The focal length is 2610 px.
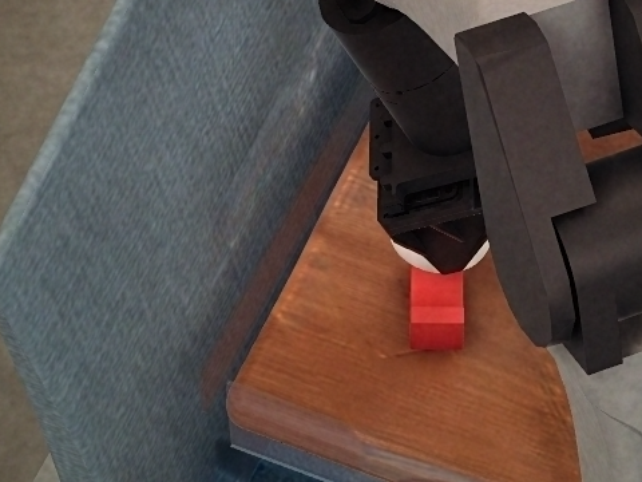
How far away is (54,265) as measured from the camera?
133.9 centimetres

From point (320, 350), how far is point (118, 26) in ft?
0.683

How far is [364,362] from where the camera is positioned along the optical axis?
1.419 metres

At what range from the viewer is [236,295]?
1.532m

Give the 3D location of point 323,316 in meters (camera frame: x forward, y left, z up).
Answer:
(1.436, -0.001, -0.042)

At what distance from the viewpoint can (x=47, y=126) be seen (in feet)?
7.705

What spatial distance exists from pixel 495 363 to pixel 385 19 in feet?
0.904

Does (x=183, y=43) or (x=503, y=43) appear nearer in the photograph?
(x=503, y=43)

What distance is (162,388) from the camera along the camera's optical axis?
1.465 meters

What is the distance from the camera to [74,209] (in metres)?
1.351

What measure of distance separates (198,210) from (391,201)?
0.207 meters

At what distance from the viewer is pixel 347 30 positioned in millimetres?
1216

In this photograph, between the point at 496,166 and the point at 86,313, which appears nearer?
the point at 496,166

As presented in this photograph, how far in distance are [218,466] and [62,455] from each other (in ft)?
0.567

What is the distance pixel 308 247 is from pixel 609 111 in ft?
1.517

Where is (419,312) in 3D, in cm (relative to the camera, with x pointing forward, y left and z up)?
(140.3, -5.3, -3.8)

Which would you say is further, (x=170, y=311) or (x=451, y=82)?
(x=170, y=311)

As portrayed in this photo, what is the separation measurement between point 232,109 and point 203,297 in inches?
4.30

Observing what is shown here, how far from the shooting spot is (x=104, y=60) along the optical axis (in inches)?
53.77

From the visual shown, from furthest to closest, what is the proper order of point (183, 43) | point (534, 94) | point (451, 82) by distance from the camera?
point (183, 43)
point (451, 82)
point (534, 94)

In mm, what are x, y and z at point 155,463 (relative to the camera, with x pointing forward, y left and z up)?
(1476, 93, -126)

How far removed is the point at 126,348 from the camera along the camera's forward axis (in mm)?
1418

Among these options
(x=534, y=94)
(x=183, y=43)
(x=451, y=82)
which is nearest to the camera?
(x=534, y=94)
